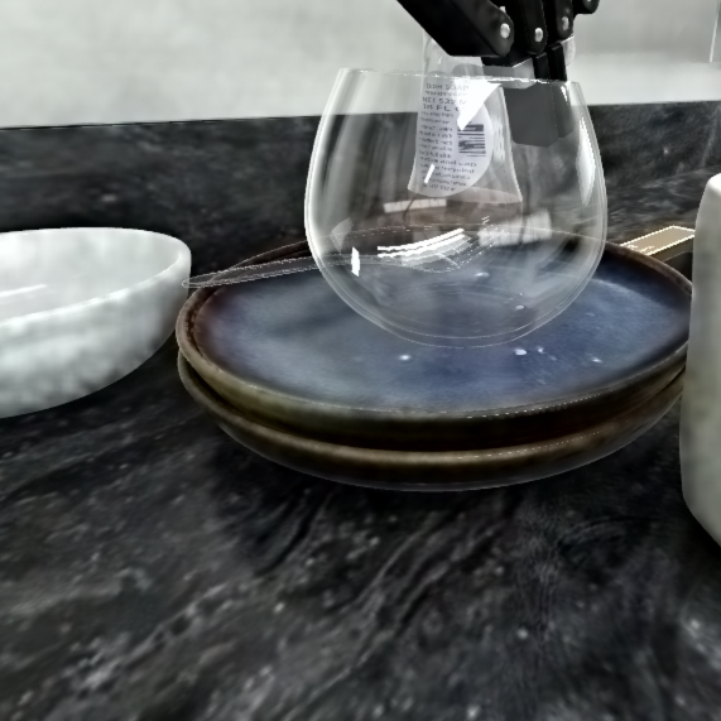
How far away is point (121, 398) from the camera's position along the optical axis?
0.297 meters

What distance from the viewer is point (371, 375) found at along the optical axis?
0.227m

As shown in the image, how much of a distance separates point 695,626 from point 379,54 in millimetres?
435

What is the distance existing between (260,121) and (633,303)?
27.1cm

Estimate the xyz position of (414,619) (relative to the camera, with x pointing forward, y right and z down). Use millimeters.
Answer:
(164, 19, 69)

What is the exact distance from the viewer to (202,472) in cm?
23.9

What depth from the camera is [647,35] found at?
0.613 meters

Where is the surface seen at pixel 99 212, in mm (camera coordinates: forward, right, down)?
(379, -129, -84)

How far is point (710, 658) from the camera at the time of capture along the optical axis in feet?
0.436

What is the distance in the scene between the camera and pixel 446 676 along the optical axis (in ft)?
0.483

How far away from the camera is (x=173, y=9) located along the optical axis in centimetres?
37.1

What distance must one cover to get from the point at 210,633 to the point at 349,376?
9.1cm

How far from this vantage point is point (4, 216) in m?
0.359
